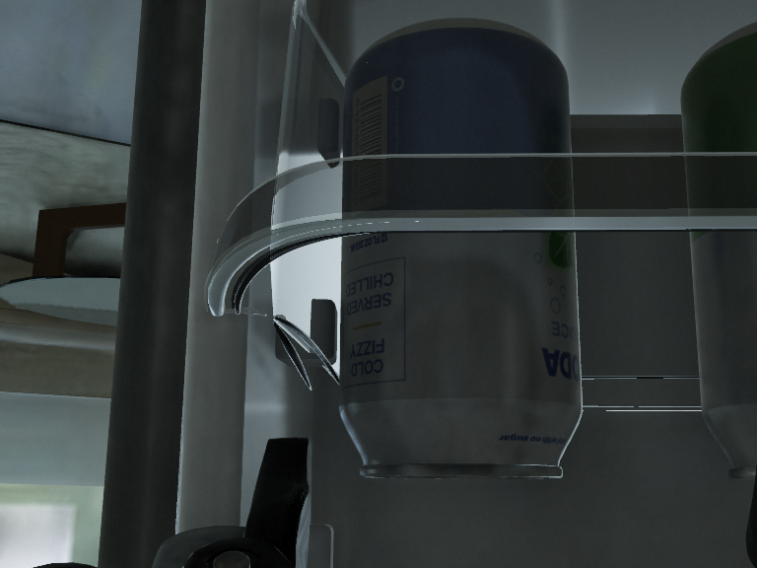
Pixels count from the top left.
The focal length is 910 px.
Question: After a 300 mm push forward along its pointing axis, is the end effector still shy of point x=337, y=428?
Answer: no

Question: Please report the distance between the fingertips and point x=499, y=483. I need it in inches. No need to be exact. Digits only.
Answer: 5

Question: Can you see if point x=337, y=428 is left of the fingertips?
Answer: yes

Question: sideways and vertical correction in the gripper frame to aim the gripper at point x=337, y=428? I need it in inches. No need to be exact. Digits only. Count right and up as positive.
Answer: (-1, -2)

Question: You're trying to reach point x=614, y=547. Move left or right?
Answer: right

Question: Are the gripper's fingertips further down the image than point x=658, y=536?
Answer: no

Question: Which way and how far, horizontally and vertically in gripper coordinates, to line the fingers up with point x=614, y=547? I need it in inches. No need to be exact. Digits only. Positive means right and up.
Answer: (2, -3)

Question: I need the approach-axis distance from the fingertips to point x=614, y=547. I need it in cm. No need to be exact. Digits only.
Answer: 11

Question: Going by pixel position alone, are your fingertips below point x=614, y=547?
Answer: no

